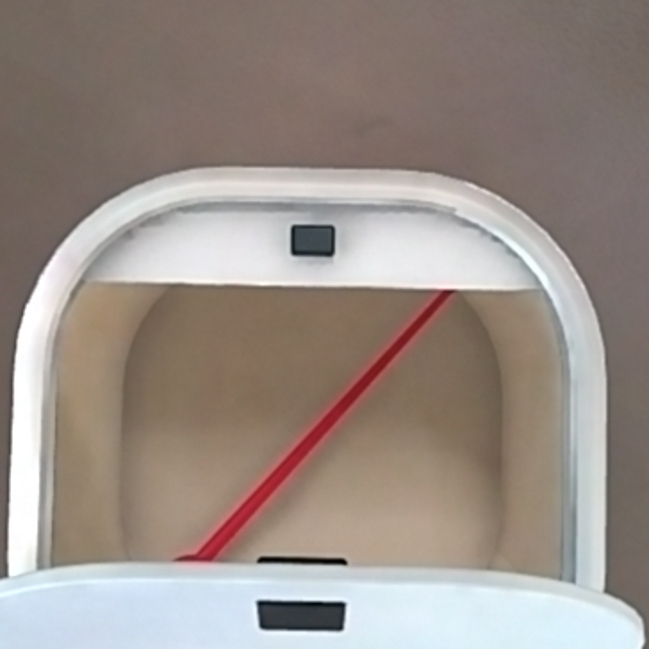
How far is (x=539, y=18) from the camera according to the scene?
0.441m

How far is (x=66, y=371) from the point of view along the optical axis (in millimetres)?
351

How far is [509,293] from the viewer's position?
1.230 feet

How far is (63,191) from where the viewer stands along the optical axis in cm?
43.9

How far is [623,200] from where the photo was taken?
439mm

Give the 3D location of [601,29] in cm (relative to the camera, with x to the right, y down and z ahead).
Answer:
(8.7, -9.3, 44.1)

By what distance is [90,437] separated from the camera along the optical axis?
15.06 inches

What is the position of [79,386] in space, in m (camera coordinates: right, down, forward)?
(-0.064, 0.016, 0.367)

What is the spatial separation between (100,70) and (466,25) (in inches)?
4.56

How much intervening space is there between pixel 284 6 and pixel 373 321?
0.340 feet

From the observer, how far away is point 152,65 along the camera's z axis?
0.440m

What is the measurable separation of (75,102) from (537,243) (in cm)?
18.8

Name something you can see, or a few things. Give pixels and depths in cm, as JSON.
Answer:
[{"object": "red stirring stick", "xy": [238, 523], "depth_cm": 41.3}]

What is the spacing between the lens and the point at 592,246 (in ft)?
1.438
